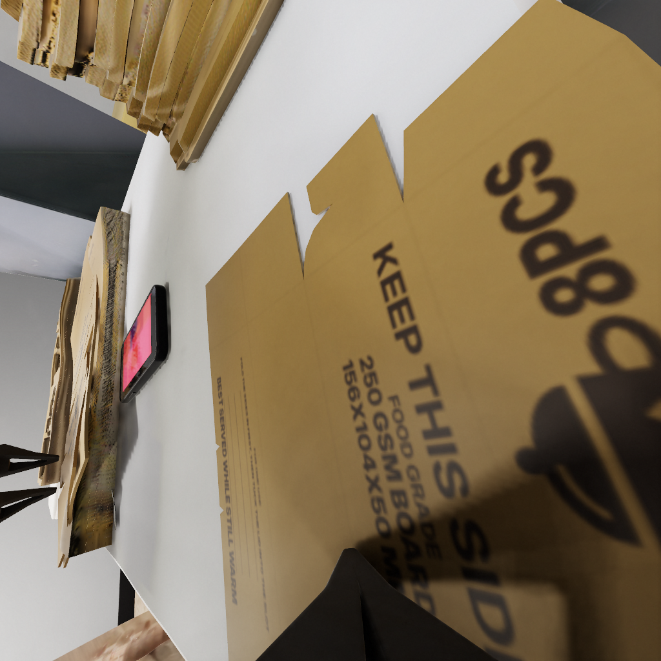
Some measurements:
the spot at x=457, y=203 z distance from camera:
79 mm.
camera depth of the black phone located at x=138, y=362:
302 mm.
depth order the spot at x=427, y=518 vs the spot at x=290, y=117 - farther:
The spot at x=290, y=117.
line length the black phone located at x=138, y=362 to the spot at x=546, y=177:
354 mm.
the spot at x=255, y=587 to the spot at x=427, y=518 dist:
106 mm.
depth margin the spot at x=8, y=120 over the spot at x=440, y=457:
490 mm.
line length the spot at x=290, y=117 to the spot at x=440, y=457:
172 mm.
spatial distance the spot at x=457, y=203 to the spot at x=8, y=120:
921 mm.
